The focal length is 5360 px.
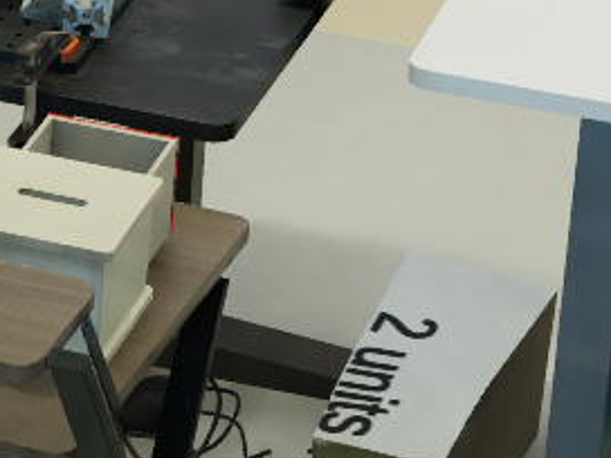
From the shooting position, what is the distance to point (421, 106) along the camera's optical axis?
20.923 feet

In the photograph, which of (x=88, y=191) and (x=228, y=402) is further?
(x=228, y=402)

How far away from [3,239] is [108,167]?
241 mm

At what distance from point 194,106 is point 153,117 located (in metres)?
0.039

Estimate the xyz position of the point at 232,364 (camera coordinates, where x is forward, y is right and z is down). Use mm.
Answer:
(5735, -78, 145)

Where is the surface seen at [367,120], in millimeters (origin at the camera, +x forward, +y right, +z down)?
(6336, 73, -129)

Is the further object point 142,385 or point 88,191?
point 142,385

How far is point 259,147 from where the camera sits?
6.254 meters

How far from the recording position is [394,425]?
530.9 centimetres

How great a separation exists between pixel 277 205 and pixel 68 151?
163.5 centimetres

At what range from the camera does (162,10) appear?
4.834m

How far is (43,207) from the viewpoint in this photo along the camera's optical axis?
4.314 m

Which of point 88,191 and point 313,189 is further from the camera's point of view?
point 313,189

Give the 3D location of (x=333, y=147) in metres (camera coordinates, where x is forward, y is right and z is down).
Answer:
(6.266, 0.033, -0.096)

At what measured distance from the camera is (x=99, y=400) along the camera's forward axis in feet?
13.490

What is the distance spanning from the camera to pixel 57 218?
4298mm

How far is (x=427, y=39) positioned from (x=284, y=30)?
5.45 inches

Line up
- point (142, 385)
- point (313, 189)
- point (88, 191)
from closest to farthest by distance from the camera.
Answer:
point (88, 191)
point (142, 385)
point (313, 189)

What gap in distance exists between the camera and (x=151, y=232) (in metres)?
4.448

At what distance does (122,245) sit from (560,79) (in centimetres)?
65.8

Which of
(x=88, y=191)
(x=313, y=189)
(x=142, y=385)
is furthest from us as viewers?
(x=313, y=189)

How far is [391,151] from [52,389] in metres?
2.022

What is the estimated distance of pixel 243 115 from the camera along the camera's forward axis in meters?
4.667
